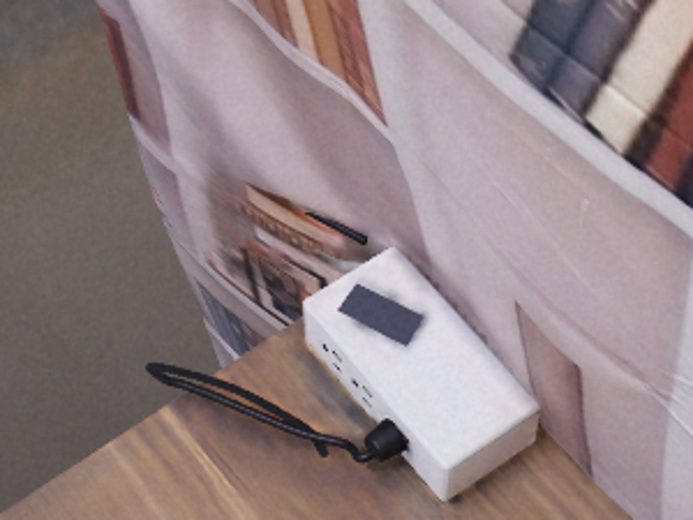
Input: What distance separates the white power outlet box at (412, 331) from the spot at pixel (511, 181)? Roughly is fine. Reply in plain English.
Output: Straight-line distance, the white power outlet box at (412, 331) to the spot at pixel (511, 181): 23 centimeters.
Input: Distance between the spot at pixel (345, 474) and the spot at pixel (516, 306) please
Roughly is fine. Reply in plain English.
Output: A string stretched from the spot at pixel (345, 474) to the spot at pixel (516, 306) would measure 18 centimeters.
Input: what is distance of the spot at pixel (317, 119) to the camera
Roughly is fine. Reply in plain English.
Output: The z-distance from the camera to the spot at pixel (317, 119) is 96 centimeters.
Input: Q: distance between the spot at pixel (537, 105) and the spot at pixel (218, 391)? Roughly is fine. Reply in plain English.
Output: The direct distance between the spot at pixel (537, 105) and the spot at pixel (218, 391) works out to 38 centimeters.
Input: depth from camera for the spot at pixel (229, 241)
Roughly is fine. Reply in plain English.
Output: In camera coordinates, the spot at pixel (229, 241) has a depth of 115 centimeters.
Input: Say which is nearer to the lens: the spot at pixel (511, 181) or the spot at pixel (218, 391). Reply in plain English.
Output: Of the spot at pixel (218, 391) and the spot at pixel (511, 181), the one nearer the lens is the spot at pixel (511, 181).
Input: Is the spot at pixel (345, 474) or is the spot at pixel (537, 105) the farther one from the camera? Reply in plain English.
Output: As for the spot at pixel (345, 474) and the spot at pixel (537, 105), the farther away is the spot at pixel (345, 474).
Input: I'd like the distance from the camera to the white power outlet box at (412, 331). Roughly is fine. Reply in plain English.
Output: Seen from the camera, the white power outlet box at (412, 331) lies at a depth of 97 centimeters.
